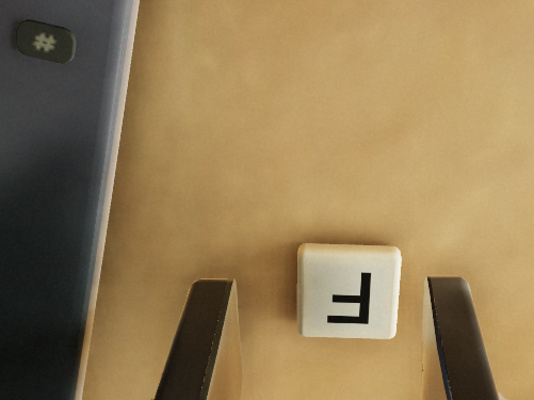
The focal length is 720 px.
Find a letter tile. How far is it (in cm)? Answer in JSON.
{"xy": [339, 284], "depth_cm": 13.1}
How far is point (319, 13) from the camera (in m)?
0.116
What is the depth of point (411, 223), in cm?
13.1
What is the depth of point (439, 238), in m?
0.132
